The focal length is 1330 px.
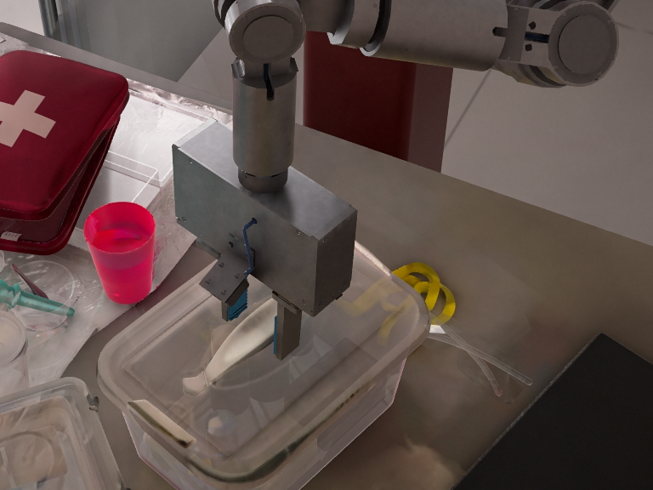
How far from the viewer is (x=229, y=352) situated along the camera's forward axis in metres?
1.079

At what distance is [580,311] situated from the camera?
1.285m

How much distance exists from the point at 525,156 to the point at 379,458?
142.5cm

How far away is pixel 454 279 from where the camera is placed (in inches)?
51.54

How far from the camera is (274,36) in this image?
0.861m

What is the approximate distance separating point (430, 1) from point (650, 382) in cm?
47.3

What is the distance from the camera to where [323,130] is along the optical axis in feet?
5.073

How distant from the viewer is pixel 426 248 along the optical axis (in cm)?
133.5

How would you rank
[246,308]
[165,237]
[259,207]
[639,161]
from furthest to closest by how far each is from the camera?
1. [639,161]
2. [165,237]
3. [246,308]
4. [259,207]

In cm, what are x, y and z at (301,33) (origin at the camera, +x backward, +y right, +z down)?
(-86.7, -1.6, -13.7)

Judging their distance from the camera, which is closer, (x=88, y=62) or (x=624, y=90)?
(x=88, y=62)

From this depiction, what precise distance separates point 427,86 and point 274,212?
0.587 metres

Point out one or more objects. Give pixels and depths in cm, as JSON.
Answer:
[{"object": "pink plastic cup", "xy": [107, 229], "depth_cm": 126.4}]

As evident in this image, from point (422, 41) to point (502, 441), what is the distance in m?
0.408

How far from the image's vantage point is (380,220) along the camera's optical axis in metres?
1.359

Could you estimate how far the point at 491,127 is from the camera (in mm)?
2563

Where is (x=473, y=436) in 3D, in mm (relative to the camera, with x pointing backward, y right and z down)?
(-1187, 131, 171)

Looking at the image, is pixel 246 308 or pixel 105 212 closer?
pixel 246 308
